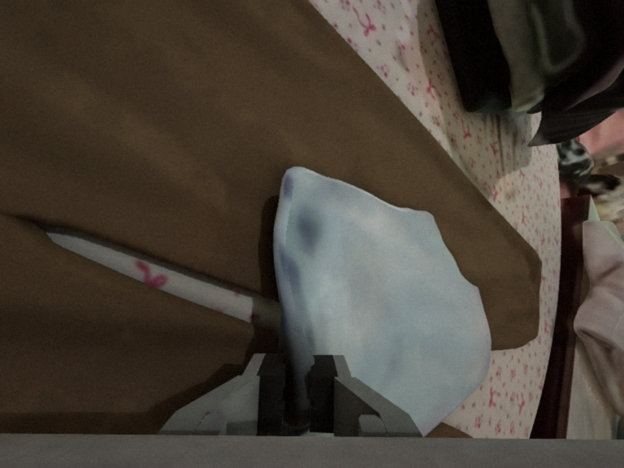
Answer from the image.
Q1. What's the z-distance of the folded grey green shirt @ (507, 26) from the camera, in centimetres? Roughly is fine.
A1. 21 cm

Q2. Which one is closer up, the point at (430, 250) or the folded black trousers @ (475, 23)?
A2. the point at (430, 250)

Q3. How much distance separates the camera from the point at (57, 254), in centimetres? Roughly is fine.
A3. 8 cm

Q4. Please give distance of the folded grey green shirt @ (507, 26) from the folded black trousers @ (475, 23). Give it in centimetres. Roughly is fine.
A4. 4 cm

Q5. how much behind the point at (15, 261) is the point at (472, 139)
Give it in centimetres. Roughly is fine.
A5. 20 cm

Q6. Less than 4 cm from the camera: is that where the point at (36, 78) is? (yes/no)
A6. no

